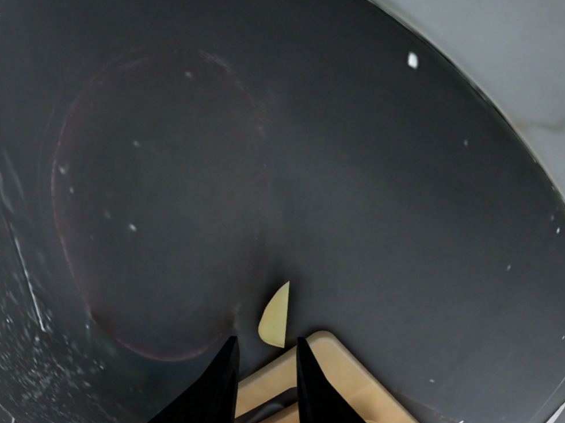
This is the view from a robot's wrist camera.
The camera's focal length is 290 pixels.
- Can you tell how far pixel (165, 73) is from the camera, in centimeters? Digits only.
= 17.0
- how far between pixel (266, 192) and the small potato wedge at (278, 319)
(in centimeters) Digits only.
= 7.9
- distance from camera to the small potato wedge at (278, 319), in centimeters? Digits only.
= 17.4
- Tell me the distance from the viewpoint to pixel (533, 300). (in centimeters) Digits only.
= 18.2
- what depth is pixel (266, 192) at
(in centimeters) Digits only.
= 17.5
